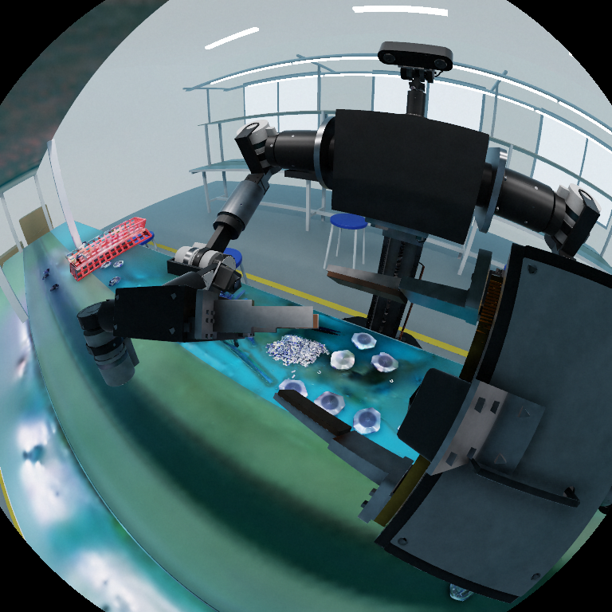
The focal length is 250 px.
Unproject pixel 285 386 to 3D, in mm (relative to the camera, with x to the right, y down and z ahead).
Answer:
(-38, 151, 459)

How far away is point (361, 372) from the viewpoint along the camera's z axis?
0.49m

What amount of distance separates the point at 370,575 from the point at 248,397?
38.3cm

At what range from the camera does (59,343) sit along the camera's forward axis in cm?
51.4

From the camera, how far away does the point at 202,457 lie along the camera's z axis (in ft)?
1.15

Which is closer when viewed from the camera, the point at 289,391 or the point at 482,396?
the point at 482,396

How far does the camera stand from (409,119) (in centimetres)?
37.7

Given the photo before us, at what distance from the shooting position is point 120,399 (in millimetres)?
415

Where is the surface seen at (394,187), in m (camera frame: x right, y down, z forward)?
(0.193, -0.257, 0.483)

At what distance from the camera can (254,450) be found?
369mm

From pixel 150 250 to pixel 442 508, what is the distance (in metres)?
1.19

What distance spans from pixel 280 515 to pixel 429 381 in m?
0.37

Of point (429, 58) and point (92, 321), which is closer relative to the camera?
point (92, 321)

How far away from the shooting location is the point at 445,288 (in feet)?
0.32

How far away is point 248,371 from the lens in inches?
19.49

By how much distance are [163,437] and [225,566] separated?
25.2cm

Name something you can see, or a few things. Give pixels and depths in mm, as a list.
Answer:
- red basket (147, 233): 1041 mm

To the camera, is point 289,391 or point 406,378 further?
point 406,378
